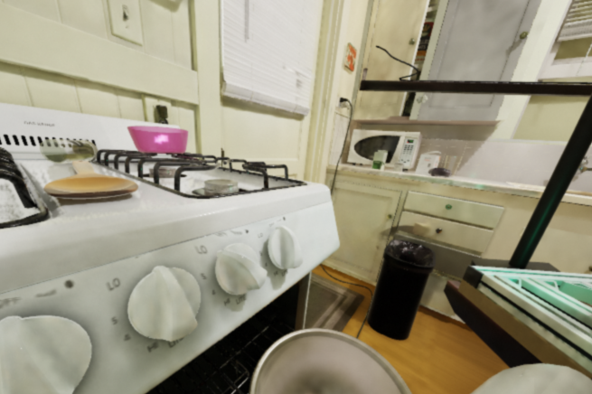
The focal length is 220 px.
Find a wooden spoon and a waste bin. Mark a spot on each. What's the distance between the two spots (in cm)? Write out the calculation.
Wooden spoon: at (90, 188), depth ≈ 22.5 cm
Waste bin: at (398, 318), depth ≈ 120.3 cm
Offset in the image plane ≈ 99.4 cm
Depth offset = 120.3 − 22.5 = 97.8 cm
Distance = √(offset in the image plane² + depth offset²) = √(99.4² + 97.8²) = 139.4 cm
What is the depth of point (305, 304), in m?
0.50
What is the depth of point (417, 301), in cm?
116.5
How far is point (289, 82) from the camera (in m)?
1.20
